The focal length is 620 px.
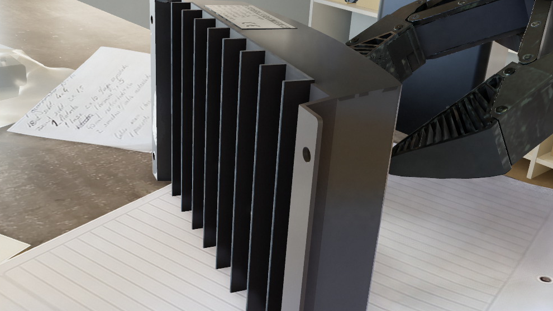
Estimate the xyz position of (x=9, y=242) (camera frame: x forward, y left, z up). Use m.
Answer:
(0.297, 0.128, -0.042)

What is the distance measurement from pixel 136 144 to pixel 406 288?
0.695 ft

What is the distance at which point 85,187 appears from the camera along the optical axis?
0.356 m

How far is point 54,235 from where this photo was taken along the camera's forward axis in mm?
308

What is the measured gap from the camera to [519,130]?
10.22 inches

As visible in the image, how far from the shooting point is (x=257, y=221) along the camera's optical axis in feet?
0.780

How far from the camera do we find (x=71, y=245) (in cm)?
29.6

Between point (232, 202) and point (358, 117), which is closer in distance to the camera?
point (358, 117)

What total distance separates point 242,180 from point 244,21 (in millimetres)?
77

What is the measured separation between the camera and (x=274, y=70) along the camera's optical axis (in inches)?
8.45

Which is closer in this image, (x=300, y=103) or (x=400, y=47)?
(x=300, y=103)

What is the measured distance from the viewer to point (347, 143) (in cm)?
20.1

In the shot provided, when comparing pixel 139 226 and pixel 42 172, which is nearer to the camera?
pixel 139 226

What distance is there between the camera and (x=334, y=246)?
0.711 feet

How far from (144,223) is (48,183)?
7.6cm

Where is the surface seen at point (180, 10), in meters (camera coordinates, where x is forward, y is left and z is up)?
(0.307, 0.048, 0.072)

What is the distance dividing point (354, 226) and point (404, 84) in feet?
2.005
